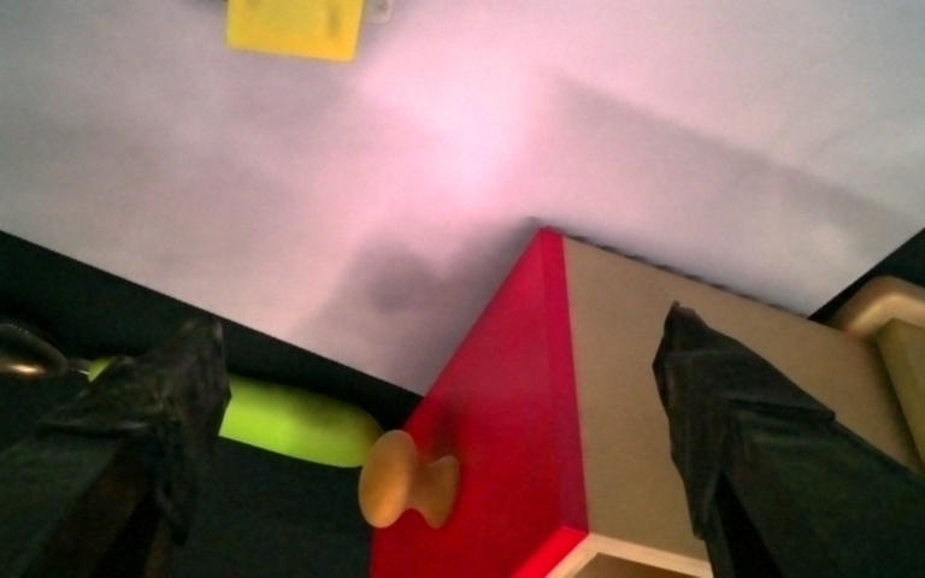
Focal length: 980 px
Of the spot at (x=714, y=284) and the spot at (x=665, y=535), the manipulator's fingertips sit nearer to the spot at (x=665, y=535).
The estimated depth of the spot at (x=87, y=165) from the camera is 9.5 inches.
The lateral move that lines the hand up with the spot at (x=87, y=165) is 3.5 inches left.
